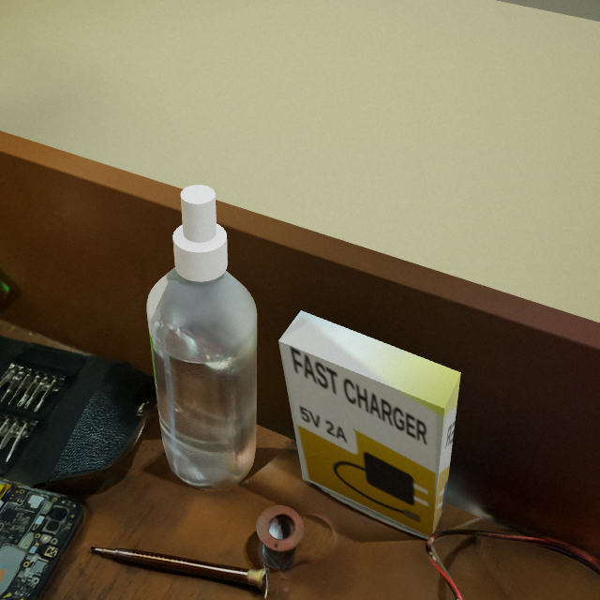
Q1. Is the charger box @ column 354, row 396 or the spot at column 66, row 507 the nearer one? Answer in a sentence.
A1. The charger box @ column 354, row 396 is closest.

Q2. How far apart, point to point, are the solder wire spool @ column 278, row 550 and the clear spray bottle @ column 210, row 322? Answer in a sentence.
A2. It comes to 0.128m.

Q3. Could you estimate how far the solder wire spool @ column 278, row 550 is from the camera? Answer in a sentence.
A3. The camera is 0.393m from the solder wire spool @ column 278, row 550.

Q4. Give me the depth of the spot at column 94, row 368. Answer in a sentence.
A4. I'd estimate 0.507m.

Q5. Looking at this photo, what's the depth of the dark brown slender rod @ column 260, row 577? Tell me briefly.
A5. 0.398m from the camera.

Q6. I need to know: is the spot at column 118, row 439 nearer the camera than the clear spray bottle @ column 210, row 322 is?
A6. No.

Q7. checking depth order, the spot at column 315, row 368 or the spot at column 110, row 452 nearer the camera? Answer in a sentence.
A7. Pretty sure it's the spot at column 315, row 368.

